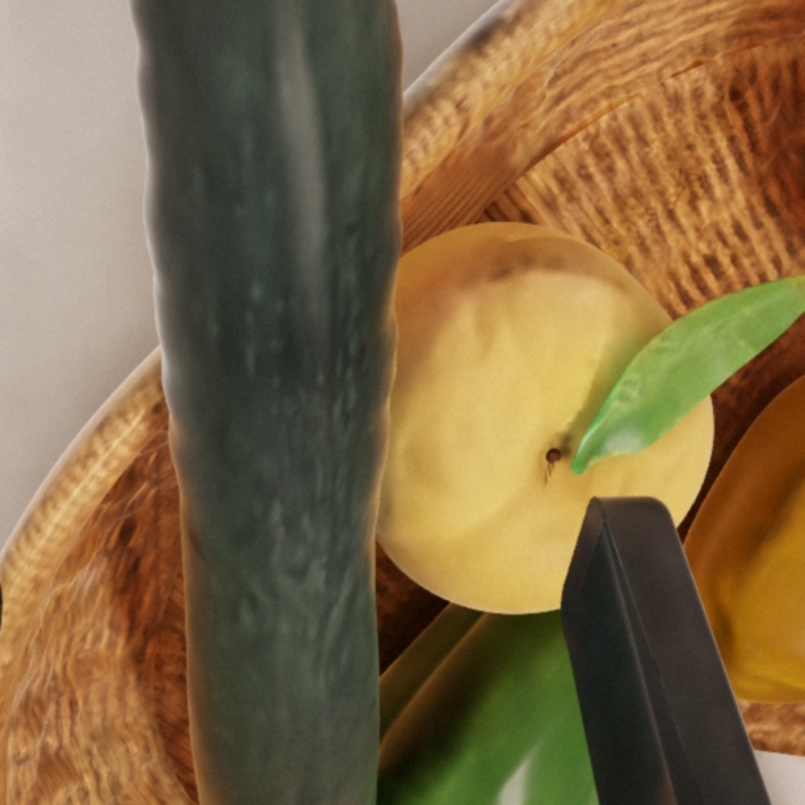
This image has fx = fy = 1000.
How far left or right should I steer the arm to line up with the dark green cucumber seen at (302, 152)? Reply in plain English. Approximately 0.002 m right.
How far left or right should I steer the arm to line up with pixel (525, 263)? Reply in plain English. Approximately 0.044 m right.
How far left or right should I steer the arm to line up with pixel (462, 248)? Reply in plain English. Approximately 0.033 m right.
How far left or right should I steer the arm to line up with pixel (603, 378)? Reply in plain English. Approximately 0.058 m right.
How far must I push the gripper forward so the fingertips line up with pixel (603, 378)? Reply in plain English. 0.062 m more.
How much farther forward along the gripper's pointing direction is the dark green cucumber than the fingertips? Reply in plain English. Around 0.033 m forward.
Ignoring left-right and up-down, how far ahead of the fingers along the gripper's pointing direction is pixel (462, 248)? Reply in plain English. Roughly 0.087 m ahead of the tips.
